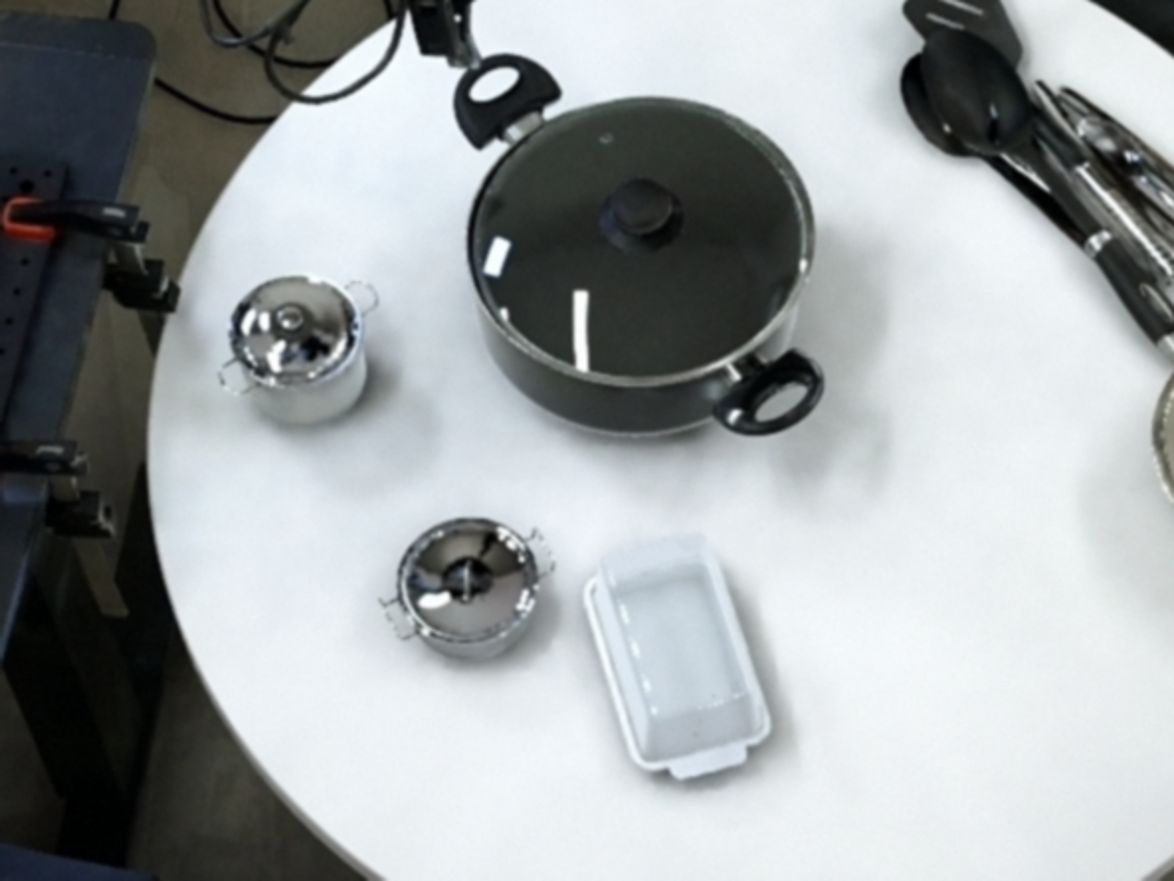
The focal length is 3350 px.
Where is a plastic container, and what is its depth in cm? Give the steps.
Position in the image: (664, 620)
Opposite edges: (642, 542), (707, 750)
Size in the image = √((707 − 642)² + (750 − 542)²) = 218 px
True size ≈ 15.1 cm
Depth = focal length × true size / size in the image = 3350 × 15.1 / 218 = 232.0 cm
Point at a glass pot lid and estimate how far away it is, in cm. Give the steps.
Position in the image: (585, 284)
Opposite edges: (473, 241), (815, 241)
Size in the image = 815 − 473 = 342 px
True size ≈ 24.8 cm
Depth = focal length × true size / size in the image = 3350 × 24.8 / 342 = 242.9 cm
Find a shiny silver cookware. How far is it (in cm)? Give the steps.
Position in the image: (452, 602)
Opposite edges: (395, 581), (538, 581)
Size in the image = 538 − 395 = 143 px
True size ≈ 10.1 cm
Depth = focal length × true size / size in the image = 3350 × 10.1 / 143 = 236.6 cm
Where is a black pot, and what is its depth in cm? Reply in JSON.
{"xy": [592, 408], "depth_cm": 242.1}
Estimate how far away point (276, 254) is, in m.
2.554
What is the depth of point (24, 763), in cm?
311.3
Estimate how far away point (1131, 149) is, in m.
2.601
